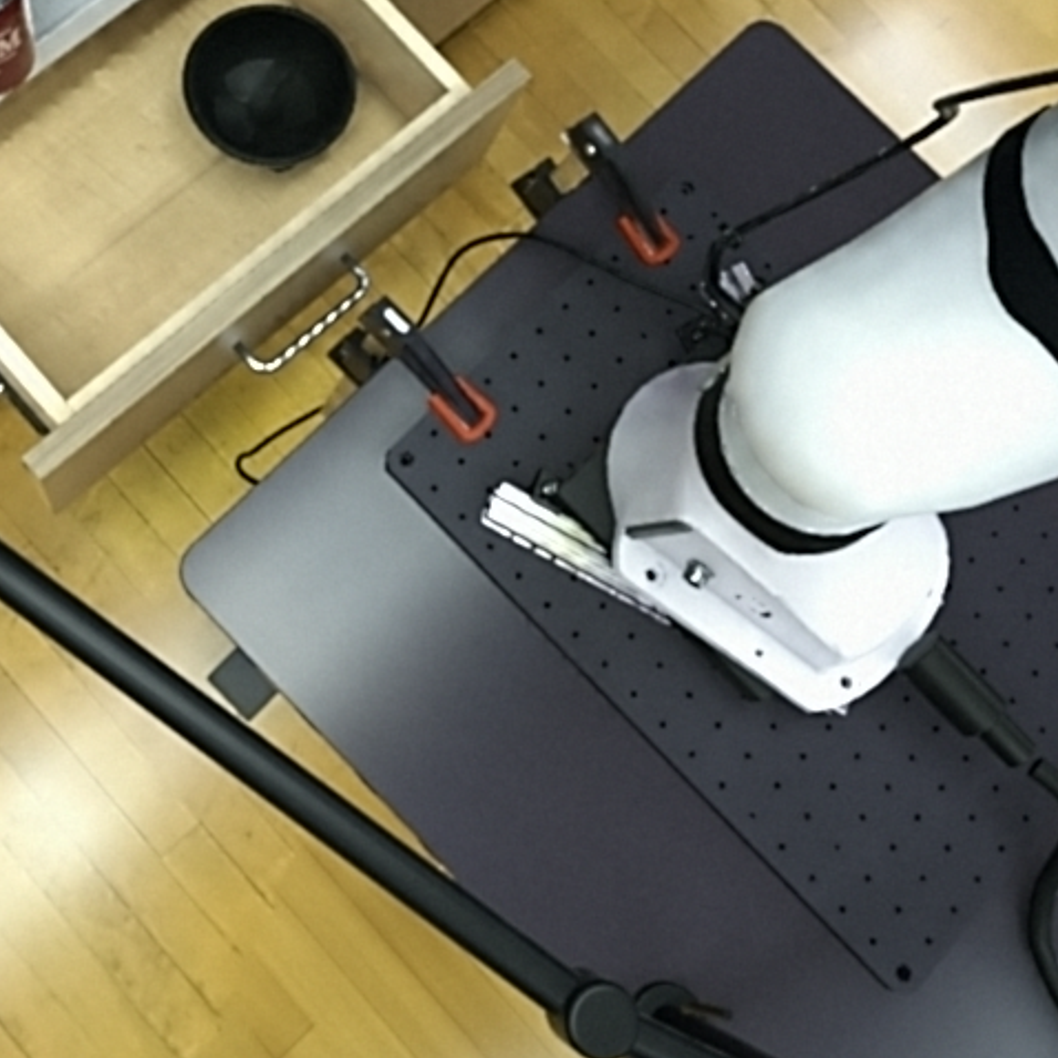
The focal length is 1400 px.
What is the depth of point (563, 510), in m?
0.875
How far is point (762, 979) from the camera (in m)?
0.852
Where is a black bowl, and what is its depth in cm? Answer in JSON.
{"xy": [271, 94], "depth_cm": 103.9}
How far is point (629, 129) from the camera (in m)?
1.864
